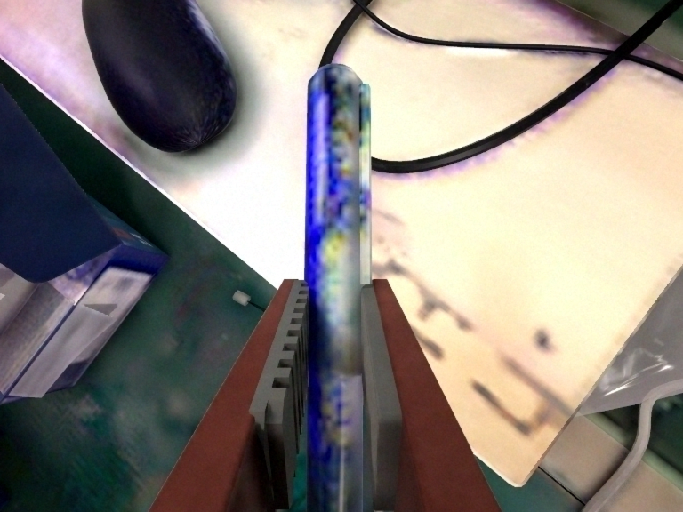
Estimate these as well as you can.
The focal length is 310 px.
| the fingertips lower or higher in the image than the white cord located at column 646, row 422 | Higher |
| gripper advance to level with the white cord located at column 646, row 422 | 5.3 cm |
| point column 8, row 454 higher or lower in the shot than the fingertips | Lower |
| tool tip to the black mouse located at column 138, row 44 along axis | 8.4 cm |
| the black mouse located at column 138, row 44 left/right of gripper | Left |
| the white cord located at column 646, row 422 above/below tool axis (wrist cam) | Down: 9.4 cm |
